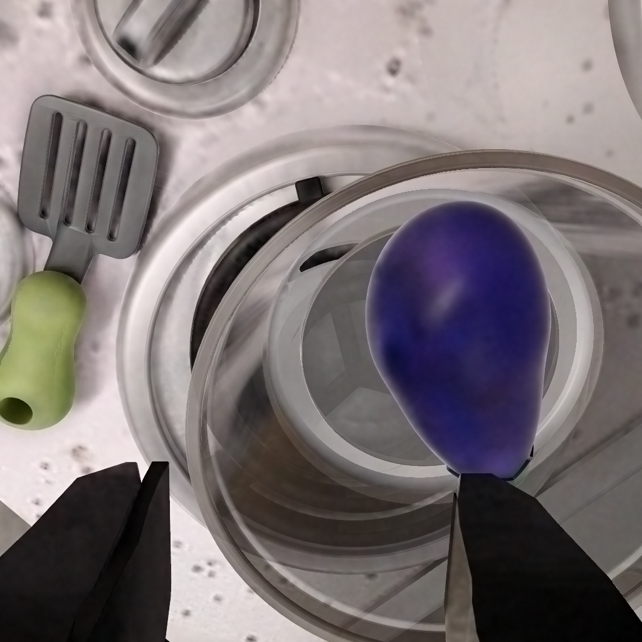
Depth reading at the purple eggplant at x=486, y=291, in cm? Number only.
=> 12.6
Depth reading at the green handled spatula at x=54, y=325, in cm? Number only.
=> 17.1
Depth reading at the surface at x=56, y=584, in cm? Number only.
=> 7.3
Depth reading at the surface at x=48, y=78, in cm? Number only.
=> 17.0
